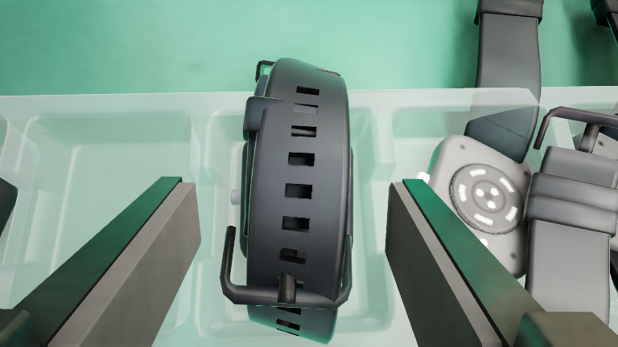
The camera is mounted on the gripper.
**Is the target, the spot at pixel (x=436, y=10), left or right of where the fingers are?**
right

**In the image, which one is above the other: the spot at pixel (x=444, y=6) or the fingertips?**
the spot at pixel (x=444, y=6)

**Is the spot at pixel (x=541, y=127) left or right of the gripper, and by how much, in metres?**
right 0.079

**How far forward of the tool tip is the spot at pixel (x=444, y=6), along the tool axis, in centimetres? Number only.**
10.7

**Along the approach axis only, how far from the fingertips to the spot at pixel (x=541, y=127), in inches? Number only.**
1.9

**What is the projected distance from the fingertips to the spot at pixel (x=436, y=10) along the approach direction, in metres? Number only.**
0.105

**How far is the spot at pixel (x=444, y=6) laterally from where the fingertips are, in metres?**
right 0.063

